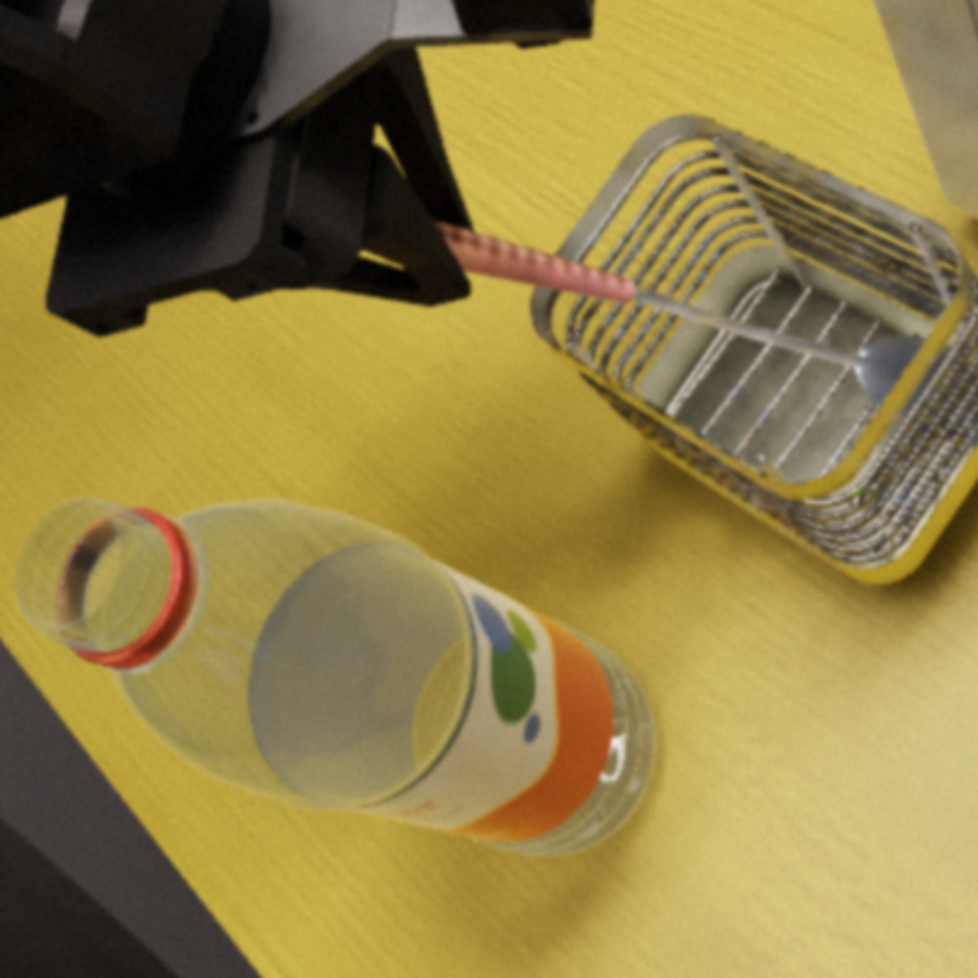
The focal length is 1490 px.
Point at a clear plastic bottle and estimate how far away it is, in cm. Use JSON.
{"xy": [551, 738], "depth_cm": 38.0}
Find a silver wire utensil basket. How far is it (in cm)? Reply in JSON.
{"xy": [748, 407], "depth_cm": 47.2}
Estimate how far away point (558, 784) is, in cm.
39.1
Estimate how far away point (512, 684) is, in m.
0.362
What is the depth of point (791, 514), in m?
0.391
